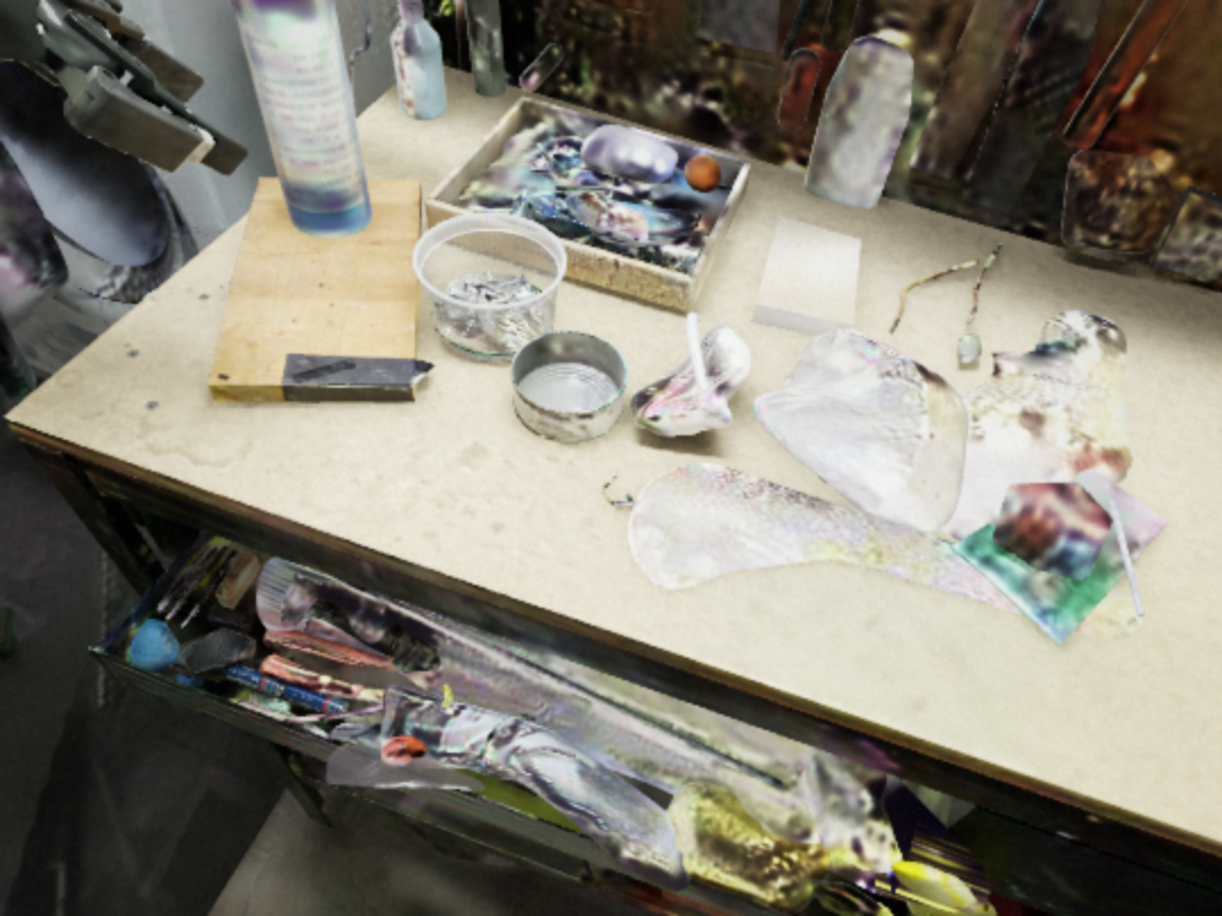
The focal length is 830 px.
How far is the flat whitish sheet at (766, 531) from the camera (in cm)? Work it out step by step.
Real size ~ 23.8 cm
Edges: (630, 521), (954, 546)
Size in the image = sqrt((954 - 630)**2 + (546 - 521)**2) = 325 px
Depth = focal length * real size / size in the image = 830 * 23.8 / 325 = 60.8 cm
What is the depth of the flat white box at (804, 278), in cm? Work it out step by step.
Real size ~ 8.6 cm
Edges: (764, 268), (856, 291)
Size in the image = sqrt((856 - 764)**2 + (291 - 268)**2) = 95 px
Depth = focal length * real size / size in the image = 830 * 8.6 / 95 = 75.1 cm
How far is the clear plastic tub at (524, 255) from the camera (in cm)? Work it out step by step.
Real size ~ 12.4 cm
Edges: (489, 213), (489, 359)
Size in the image = 359 - 213 = 146 px
Depth = focal length * real size / size in the image = 830 * 12.4 / 146 = 70.5 cm
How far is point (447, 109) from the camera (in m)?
0.874
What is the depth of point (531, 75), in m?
0.796
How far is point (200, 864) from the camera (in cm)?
121.8
